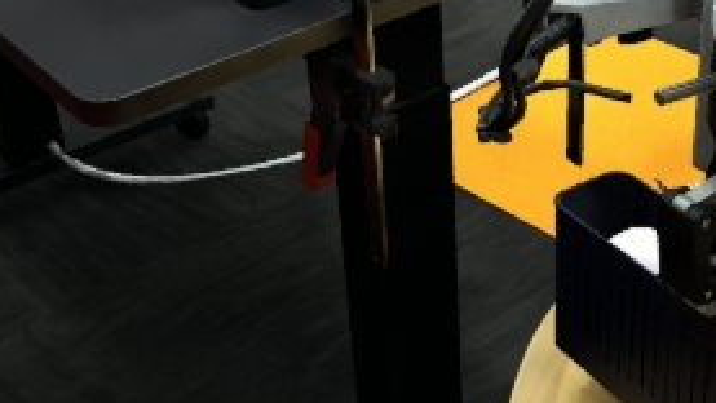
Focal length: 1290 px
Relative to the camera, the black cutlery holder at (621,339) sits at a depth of 0.8 meters.
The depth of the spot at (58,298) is 1.9 meters.
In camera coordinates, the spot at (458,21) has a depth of 2.5 meters.
